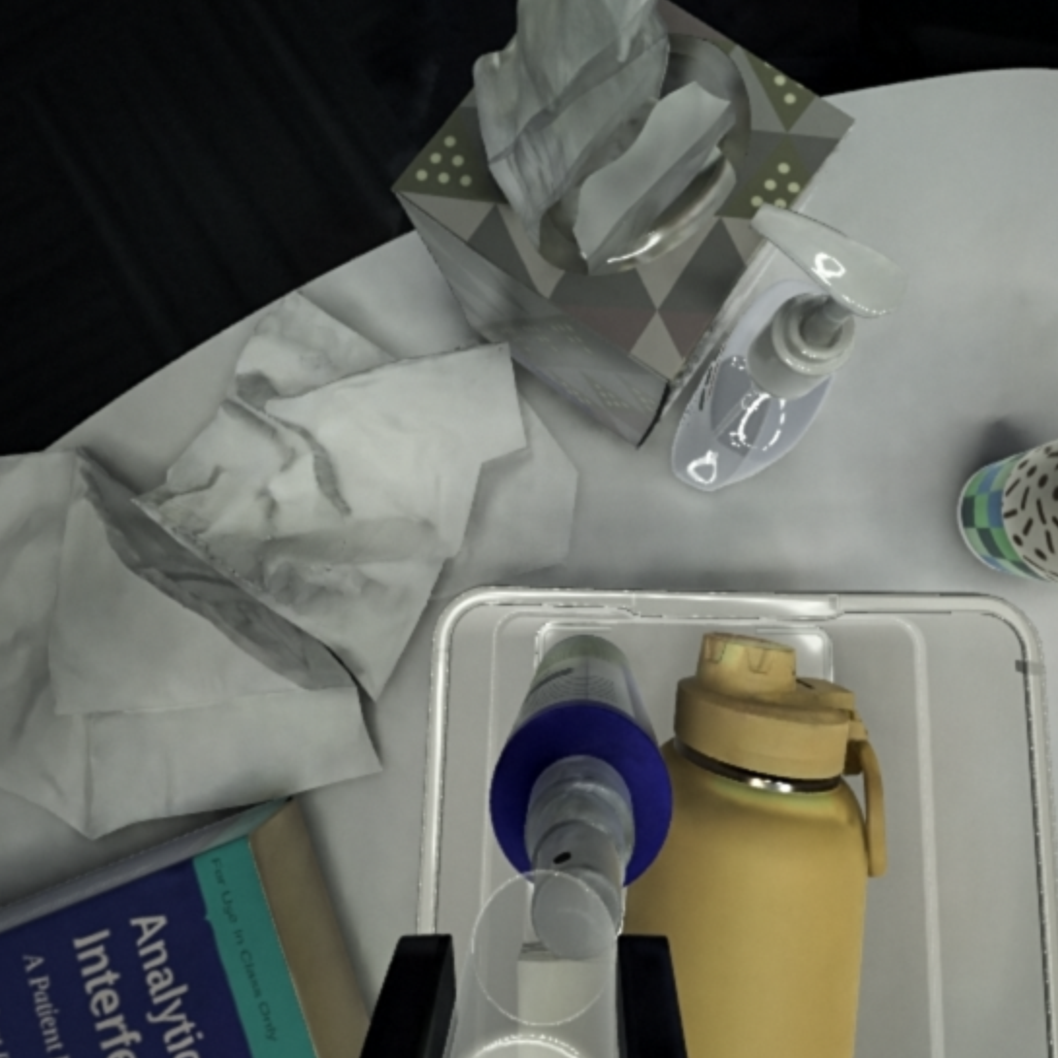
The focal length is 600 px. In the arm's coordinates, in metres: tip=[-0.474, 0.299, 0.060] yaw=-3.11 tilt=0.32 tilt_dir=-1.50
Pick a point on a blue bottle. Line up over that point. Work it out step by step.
Blue bottle: at (602, 688)
Where the gripper would land: (559, 794)
Error right in the image ≈ 0.011 m
Error up in the image ≈ 0.015 m
Image right, in the arm's axes = (cos(yaw), sin(yaw)) = (cos(-3.11), sin(-3.11)) = (-1.000, -0.032)
Image up, in the arm's axes = (-sin(yaw), cos(yaw)) = (0.032, -1.000)
Move = error right × image right + error up × image up = 0.011 × (-1.000, -0.032) + 0.015 × (0.032, -1.000) = (-0.011, -0.015) m
Target = tip + move = (-0.474, 0.299) + (-0.011, -0.015) = (-0.485, 0.284) m
Length of the move = √((-0.011)² + (-0.015)²) = 0.019 m
Lined up before the move (within 0.02 m)? 0.019 < 0.02, so yes
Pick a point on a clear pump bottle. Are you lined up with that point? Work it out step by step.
Clear pump bottle: at (750, 424)
Where the gripper would land: (559, 794)
Error right in the image ≈ 0.064 m
Error up in the image ≈ 0.103 m
Image right, in the arm's axes = (cos(yaw), sin(yaw)) = (cos(-3.11), sin(-3.11)) = (-1.000, -0.032)
Image up, in the arm's axes = (-sin(yaw), cos(yaw)) = (0.032, -1.000)
Move = error right × image right + error up × image up = 0.064 × (-1.000, -0.032) + 0.103 × (0.032, -1.000) = (-0.061, -0.105) m
Target = tip + move = (-0.474, 0.299) + (-0.061, -0.105) = (-0.535, 0.194) m
Length of the move = √((-0.061)² + (-0.105)²) = 0.121 m
Lined up (within 0.02 m)? 0.121 ≥ 0.02, so no
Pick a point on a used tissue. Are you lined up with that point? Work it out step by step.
Used tissue: at (363, 480)
Where the gripper would land: (559, 794)
Error right in the image ≈ -0.106 m
Error up in the image ≈ 0.092 m
Image right, in the arm's axes = (cos(yaw), sin(yaw)) = (cos(-3.11), sin(-3.11)) = (-1.000, -0.032)
Image up, in the arm's axes = (-sin(yaw), cos(yaw)) = (0.032, -1.000)
Move = error right × image right + error up × image up = -0.106 × (-1.000, -0.032) + 0.092 × (0.032, -1.000) = (0.109, -0.089) m
Target = tip + move = (-0.474, 0.299) + (0.109, -0.089) = (-0.365, 0.210) m
Length of the move = √(0.109² + (-0.089)²) = 0.141 m
Lined up (within 0.02 m)? 0.141 ≥ 0.02, so no
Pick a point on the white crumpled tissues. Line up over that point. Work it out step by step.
White crumpled tissues: at (218, 686)
Where the gripper would land: (559, 794)
Error right in the image ≈ -0.160 m
Error up in the image ≈ -0.003 m
Image right, in the arm's axes = (cos(yaw), sin(yaw)) = (cos(-3.11), sin(-3.11)) = (-1.000, -0.032)
Image up, in the arm's axes = (-sin(yaw), cos(yaw)) = (0.032, -1.000)
Move = error right × image right + error up × image up = -0.160 × (-1.000, -0.032) + (-0.003) × (0.032, -1.000) = (0.160, 0.008) m
Target = tip + move = (-0.474, 0.299) + (0.160, 0.008) = (-0.314, 0.307) m
Length of the move = √(0.160² + 0.008²) = 0.160 m
Lined up before the move (within 0.02 m)? 0.160 ≥ 0.02, so no
